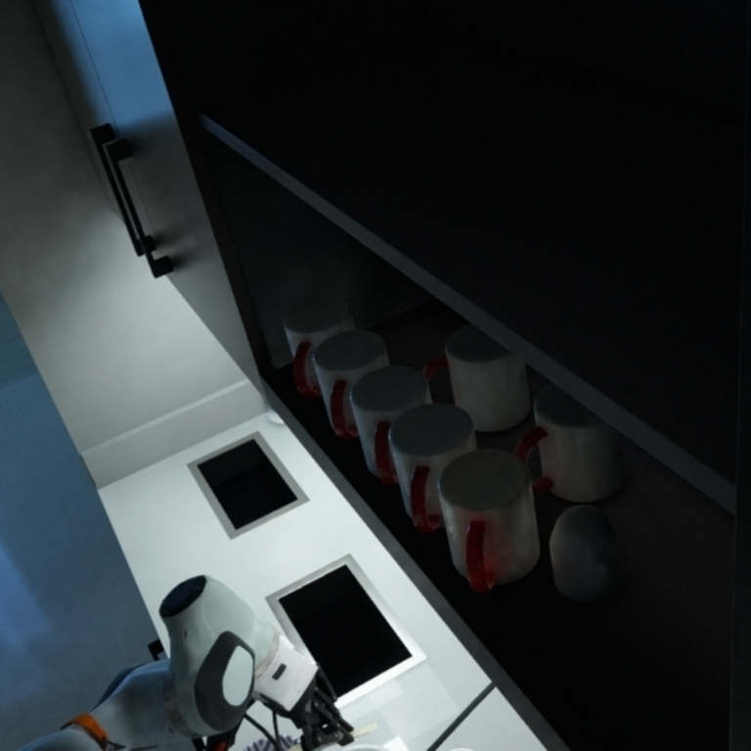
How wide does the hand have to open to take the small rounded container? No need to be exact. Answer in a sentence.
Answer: It measures about 2 inches.
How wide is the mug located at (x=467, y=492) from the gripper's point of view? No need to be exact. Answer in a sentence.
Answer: It measures about 3 inches.
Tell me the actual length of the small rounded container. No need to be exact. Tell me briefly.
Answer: Estimated 3 inches.
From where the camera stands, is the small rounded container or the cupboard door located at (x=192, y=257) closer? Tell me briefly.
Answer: the small rounded container
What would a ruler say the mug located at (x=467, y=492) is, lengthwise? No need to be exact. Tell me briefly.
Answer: 5 inches, roughly.
